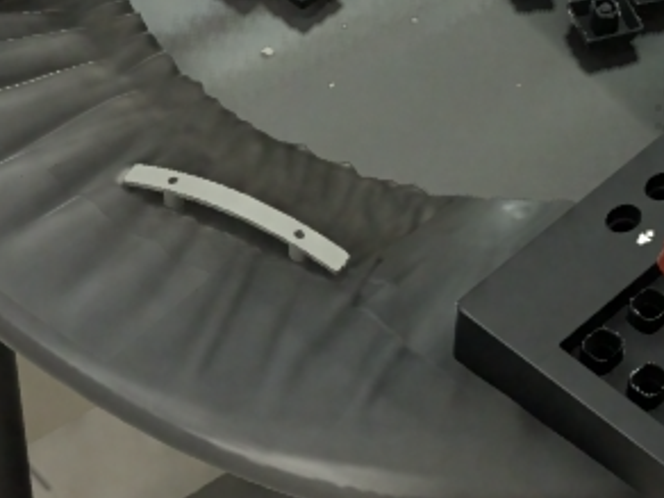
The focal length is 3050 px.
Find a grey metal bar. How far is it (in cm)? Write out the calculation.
Location: (264, 214)
Edges: (132, 168), (347, 260)
Size in the image = √((347 - 132)² + (260 - 168)²) = 234 px
Real size ≈ 6.7 cm
Distance = focal length × real size / size in the image = 3050 × 6.7 / 234 = 87.3 cm
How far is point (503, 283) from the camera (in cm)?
80.0
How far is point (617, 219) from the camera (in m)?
0.822
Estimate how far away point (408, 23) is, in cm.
88.8
